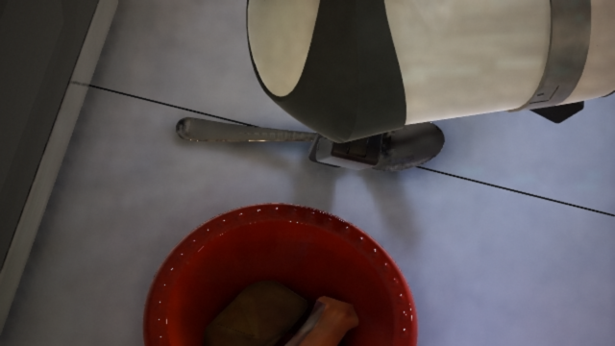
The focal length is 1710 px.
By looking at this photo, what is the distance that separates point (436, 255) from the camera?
1.014 m

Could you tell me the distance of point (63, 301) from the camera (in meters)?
0.988

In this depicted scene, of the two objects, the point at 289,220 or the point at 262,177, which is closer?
the point at 289,220

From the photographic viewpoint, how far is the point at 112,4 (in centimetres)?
105.6

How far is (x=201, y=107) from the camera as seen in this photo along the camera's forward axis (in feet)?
3.475

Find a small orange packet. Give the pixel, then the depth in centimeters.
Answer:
(321, 319), 97.5 centimeters

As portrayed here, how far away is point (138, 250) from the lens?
1007 millimetres

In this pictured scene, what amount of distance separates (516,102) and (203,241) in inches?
10.42

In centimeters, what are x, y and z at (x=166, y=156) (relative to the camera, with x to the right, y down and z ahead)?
(-8.6, -1.0, 104.0)

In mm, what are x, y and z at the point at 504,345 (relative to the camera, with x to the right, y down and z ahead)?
(114, 100, 987)

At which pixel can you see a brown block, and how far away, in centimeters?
[244, 314], 97.6 centimeters

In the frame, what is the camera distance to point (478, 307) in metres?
0.998

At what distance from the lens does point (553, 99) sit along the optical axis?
29.68 inches

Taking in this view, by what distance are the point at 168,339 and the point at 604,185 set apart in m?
0.295

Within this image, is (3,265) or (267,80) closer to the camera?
(267,80)

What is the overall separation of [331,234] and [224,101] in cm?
14.2

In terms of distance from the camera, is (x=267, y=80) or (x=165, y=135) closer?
(x=267, y=80)

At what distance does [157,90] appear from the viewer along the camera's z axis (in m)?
1.064

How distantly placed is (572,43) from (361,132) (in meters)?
0.098
